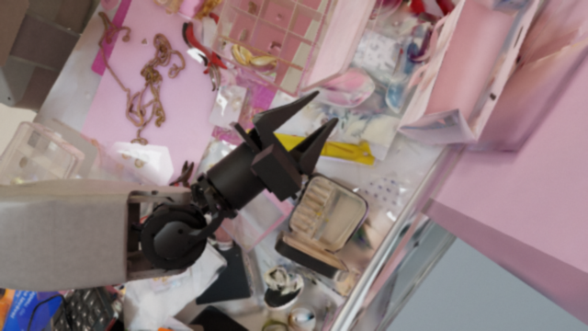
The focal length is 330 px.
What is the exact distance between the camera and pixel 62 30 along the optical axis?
0.874m

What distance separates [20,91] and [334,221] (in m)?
1.071

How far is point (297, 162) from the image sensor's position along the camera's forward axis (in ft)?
1.172

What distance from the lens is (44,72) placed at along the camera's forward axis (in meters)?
1.056

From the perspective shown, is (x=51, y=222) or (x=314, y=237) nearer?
(x=51, y=222)

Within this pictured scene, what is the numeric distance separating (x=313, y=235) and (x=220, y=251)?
154 millimetres

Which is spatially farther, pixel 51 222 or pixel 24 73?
pixel 24 73

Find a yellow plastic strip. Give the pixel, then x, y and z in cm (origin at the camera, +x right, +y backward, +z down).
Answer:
(339, 151), at (7.3, -53.5, -2.3)

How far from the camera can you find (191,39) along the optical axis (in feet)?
1.782

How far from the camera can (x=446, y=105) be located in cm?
36.6

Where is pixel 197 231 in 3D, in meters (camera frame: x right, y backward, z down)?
(-0.096, -0.329, 0.065)

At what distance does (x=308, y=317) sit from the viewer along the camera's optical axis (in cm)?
53.6

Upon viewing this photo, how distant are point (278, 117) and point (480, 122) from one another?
0.202m

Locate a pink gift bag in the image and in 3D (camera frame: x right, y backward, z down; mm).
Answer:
(463, 41), at (185, -362, -135)

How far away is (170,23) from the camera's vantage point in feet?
1.827

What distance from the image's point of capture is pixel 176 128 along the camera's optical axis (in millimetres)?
565

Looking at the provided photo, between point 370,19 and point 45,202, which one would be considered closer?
point 45,202

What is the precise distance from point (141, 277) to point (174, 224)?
0.069 m

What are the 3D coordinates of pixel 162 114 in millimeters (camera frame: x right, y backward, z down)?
(-224, -562, -87)

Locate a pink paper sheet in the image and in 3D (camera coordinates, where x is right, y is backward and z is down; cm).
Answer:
(186, 96), at (-18.3, -56.0, -11.7)

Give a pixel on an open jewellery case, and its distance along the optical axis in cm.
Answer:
[321,223], 54.4 cm
